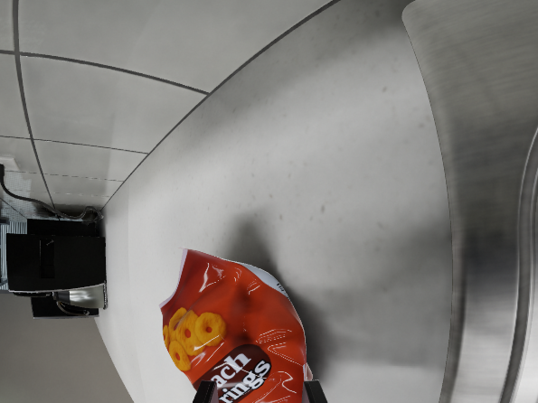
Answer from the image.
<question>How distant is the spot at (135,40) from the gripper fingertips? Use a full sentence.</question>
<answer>Measured at the fingertips, my distance to the spot at (135,40) is 9.7 in.</answer>
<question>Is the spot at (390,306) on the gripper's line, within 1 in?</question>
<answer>no</answer>
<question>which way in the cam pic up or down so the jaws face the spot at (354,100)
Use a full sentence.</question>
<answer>Pointing the TCP at the spot at (354,100) means moving it in the image up.</answer>
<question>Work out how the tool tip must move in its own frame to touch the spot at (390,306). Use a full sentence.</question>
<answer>In the end effector's own frame, reaching the spot at (390,306) takes a move of 2.4 in right, 1.6 in up and 0.3 in forward.</answer>
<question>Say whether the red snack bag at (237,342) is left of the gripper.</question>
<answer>yes</answer>
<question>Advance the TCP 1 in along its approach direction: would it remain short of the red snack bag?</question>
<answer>yes</answer>
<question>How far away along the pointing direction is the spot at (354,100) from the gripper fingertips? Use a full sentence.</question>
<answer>The approach-axis offset between the TCP and the spot at (354,100) is 0.8 in.</answer>
